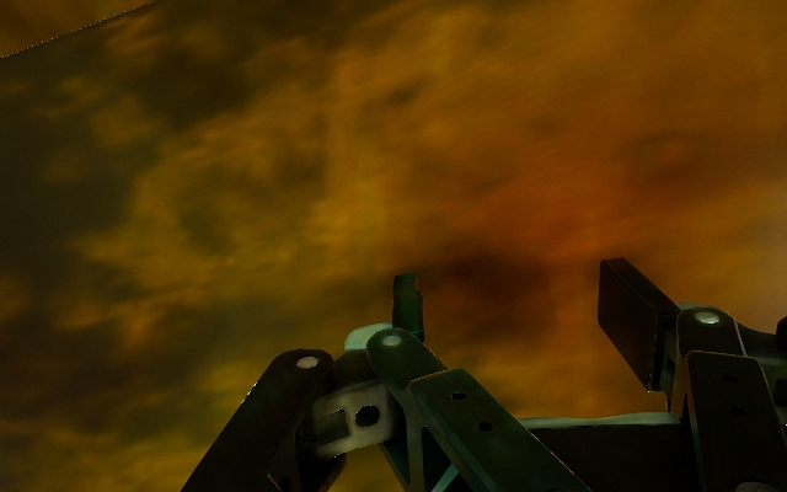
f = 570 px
(1) From the wrist camera, does pixel [219, 166] show up left or right of the gripper?
A. left
B. right
Solution: A
(2) Fingertips: closer than 4.6 centimetres to pixel [358, 212]?
A. No
B. Yes
Solution: A
(3) distance from fingertips to pixel [178, 372]?
A. 3.3 centimetres
B. 5.4 centimetres
C. 14.8 centimetres
D. 9.0 centimetres
Solution: C
(4) How far in the gripper's pointing direction does pixel [219, 166] lie beyond the fingertips?
A. 12.1 centimetres
B. 8.1 centimetres
Solution: B
(5) In this wrist-cam shot, should you move up or down to point straight at pixel [219, 166]?
A. down
B. up
Solution: B
